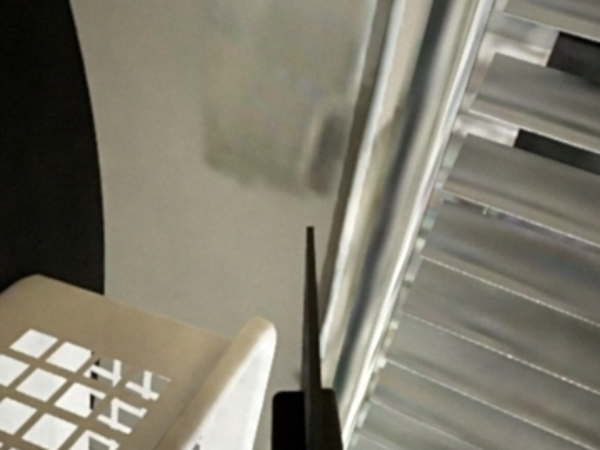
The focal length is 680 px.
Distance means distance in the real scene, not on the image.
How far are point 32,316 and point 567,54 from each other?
0.48m

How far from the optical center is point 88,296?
1.006 ft

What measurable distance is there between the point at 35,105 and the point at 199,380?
0.449 feet

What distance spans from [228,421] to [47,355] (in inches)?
3.94

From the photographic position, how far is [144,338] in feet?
0.93

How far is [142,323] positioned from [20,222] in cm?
7.6

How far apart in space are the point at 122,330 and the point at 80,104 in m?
0.11

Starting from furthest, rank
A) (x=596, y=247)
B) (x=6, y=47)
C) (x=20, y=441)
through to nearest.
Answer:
1. (x=596, y=247)
2. (x=6, y=47)
3. (x=20, y=441)

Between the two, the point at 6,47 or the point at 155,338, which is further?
the point at 155,338

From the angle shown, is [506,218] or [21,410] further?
[506,218]

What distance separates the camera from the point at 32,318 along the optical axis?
0.29 metres

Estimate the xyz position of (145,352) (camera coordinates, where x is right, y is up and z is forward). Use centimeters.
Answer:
(-6.4, -5.3, 27.7)

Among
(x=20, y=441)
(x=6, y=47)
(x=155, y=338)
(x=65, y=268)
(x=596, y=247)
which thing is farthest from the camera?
(x=596, y=247)

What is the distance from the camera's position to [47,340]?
1.157ft

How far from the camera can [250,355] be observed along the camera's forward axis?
0.877ft

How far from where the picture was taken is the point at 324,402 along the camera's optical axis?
0.13 m

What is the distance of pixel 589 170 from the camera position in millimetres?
630

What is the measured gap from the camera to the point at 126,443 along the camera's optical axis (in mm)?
236

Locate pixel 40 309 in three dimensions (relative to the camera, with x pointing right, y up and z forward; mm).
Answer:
(-114, -37, 294)

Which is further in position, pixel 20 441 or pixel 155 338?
pixel 155 338

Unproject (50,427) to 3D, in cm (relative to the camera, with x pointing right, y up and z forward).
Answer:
(-14.5, -11.8, 39.0)

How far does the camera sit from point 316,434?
4.09 inches
